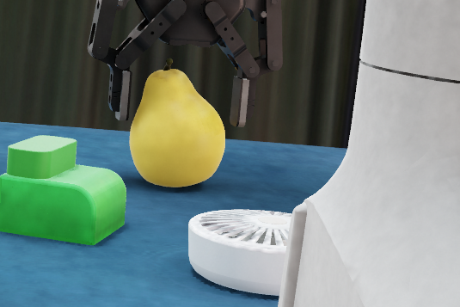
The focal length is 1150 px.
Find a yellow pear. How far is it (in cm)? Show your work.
Position in the image: (186, 126)
Edge pixels: (141, 99), (208, 178)
Apparent span = sqrt((208 - 141)^2 + (178 - 99)^2) = 104 px
Actual span ≈ 7.8 cm
Depth = focal length * actual span / apparent span = 1150 * 7.8 / 104 = 86.2 cm
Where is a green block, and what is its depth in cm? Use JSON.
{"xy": [76, 194], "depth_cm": 68.3}
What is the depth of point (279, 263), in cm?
60.6
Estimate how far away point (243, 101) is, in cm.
88.4
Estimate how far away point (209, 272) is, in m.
0.624
